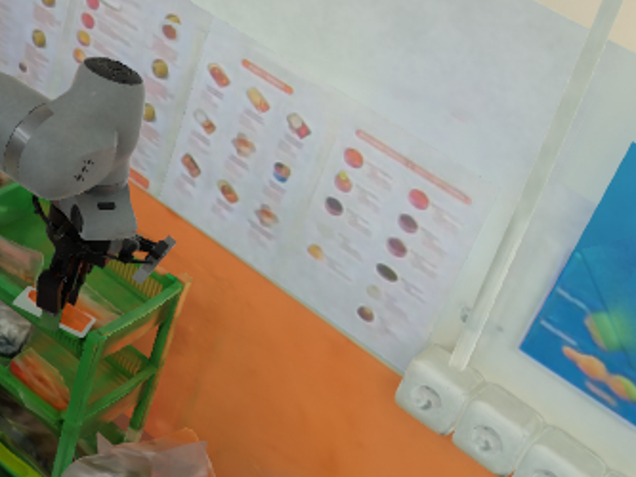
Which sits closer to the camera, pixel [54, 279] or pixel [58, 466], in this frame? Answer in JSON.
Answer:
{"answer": "pixel [54, 279]"}
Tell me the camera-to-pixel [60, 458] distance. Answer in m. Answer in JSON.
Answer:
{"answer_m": 1.64}
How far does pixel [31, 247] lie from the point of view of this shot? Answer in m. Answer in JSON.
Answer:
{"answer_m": 1.70}
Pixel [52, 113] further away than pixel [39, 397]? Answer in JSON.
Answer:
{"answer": false}
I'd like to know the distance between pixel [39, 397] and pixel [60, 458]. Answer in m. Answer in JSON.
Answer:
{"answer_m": 0.09}
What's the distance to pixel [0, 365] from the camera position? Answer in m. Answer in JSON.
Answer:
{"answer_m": 1.67}
